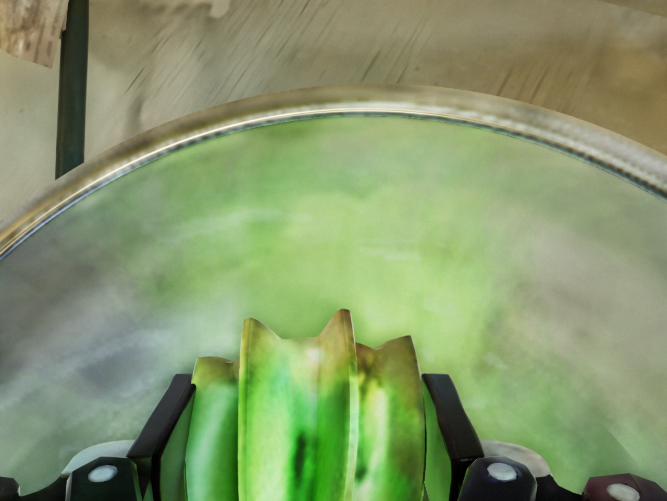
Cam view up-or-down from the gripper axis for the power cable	up
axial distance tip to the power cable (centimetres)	5.7
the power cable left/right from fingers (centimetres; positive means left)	+8.0
